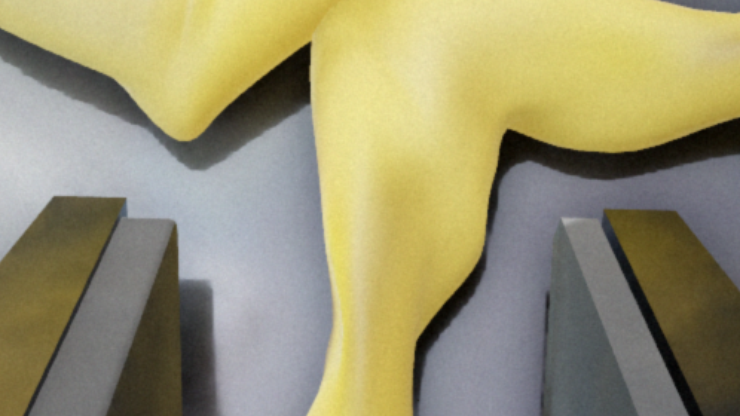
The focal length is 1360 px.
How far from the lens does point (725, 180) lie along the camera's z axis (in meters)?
0.088

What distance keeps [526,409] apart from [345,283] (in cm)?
1.9

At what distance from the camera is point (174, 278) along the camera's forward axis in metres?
0.075

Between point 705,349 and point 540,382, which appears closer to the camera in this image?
point 705,349

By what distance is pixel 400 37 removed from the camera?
0.254ft

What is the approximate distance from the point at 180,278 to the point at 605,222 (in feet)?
0.089

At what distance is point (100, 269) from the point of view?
68 mm

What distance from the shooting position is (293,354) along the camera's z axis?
3.32 inches

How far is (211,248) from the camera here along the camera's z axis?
0.086m

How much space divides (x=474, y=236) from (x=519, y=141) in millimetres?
12

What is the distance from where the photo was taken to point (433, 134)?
7.6 centimetres

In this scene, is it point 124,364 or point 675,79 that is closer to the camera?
point 124,364

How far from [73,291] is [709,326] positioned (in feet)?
0.097

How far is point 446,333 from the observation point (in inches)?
3.34

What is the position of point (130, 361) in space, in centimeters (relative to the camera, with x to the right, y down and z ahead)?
(-1.1, 0.7, 6.0)

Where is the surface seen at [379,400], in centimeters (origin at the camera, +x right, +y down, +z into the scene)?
(0.0, 1.0, 7.0)

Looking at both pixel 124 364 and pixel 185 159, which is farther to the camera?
pixel 185 159

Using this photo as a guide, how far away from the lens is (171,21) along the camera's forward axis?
78mm

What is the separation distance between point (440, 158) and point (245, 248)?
0.053ft

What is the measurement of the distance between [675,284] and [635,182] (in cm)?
2.2

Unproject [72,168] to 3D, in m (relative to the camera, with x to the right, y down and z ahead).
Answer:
(-0.019, -0.003, 0.087)
